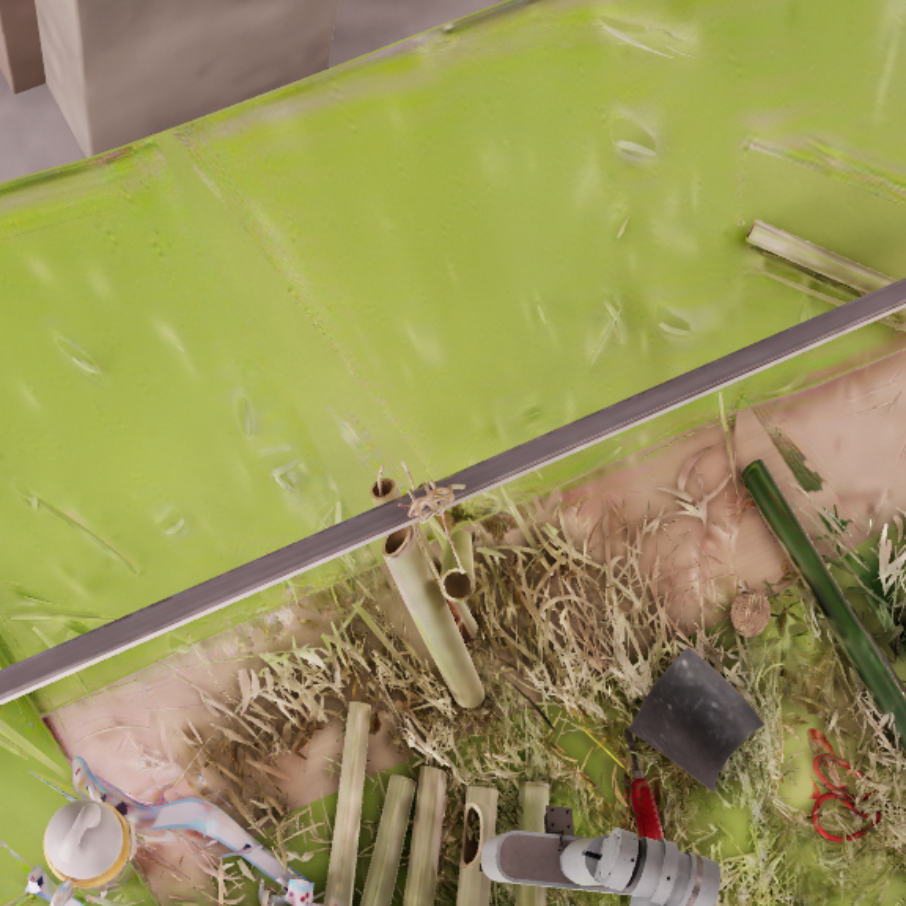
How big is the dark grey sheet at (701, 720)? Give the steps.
Actual size: about 11.4 cm
Edge pixels: (654, 686), (737, 747)
Apparent size = sqrt((737 - 654)^2 + (747 - 686)^2) = 103 px
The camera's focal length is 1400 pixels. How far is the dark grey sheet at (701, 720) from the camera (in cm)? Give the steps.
Distance from the camera = focal length * actual size / apparent size = 1400 * 11.4 / 103 = 155.0 cm
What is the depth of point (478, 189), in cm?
184.0
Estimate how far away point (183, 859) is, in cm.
151.3
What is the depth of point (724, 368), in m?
1.460
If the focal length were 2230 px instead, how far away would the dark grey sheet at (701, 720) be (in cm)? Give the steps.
Distance from the camera = focal length * actual size / apparent size = 2230 * 11.4 / 103 = 246.8 cm
